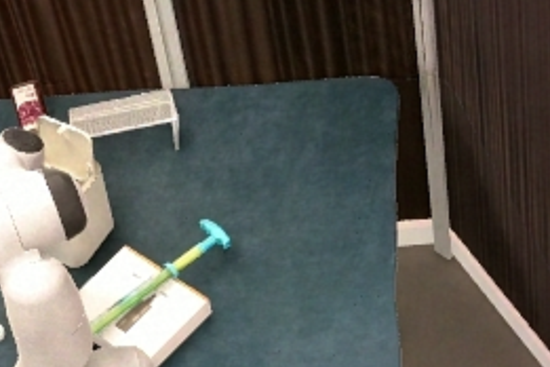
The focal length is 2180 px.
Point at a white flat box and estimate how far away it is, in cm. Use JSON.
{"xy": [167, 315], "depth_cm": 374.2}
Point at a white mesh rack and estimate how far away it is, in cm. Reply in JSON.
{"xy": [97, 112], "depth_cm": 404.7}
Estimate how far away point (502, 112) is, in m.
3.957
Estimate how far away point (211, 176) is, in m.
3.961
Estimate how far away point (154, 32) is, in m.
4.158
